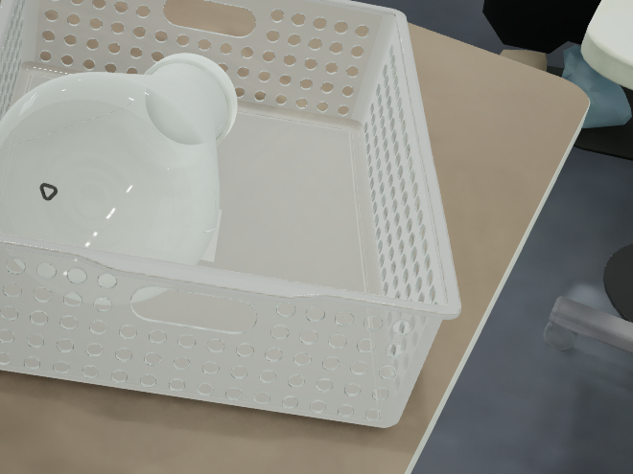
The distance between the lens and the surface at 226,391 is 26 inches.
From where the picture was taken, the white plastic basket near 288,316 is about 25 inches away.
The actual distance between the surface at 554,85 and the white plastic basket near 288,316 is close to 17 inches.
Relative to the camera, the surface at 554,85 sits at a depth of 40 inches.
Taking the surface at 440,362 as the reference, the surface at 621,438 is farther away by 59 inches.
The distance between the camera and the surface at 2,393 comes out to 26 inches.
